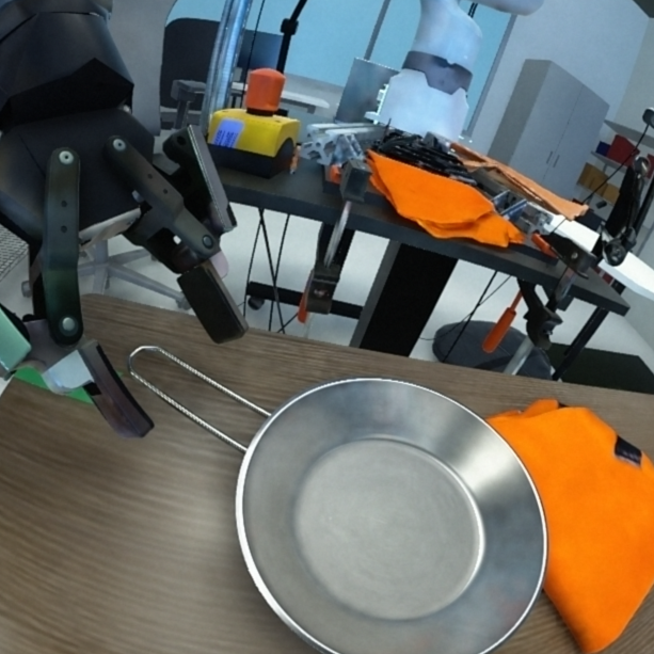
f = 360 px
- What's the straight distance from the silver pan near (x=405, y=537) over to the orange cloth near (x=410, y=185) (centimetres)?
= 32.1
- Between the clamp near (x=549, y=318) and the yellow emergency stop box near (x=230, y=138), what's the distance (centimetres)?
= 38.2
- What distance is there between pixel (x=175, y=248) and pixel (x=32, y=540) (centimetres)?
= 14.3
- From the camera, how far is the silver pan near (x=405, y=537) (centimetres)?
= 13.3
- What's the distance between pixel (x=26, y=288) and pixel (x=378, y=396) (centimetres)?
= 143.0
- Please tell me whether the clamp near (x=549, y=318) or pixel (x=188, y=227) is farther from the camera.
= clamp near (x=549, y=318)
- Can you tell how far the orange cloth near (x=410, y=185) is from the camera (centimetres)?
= 34.2
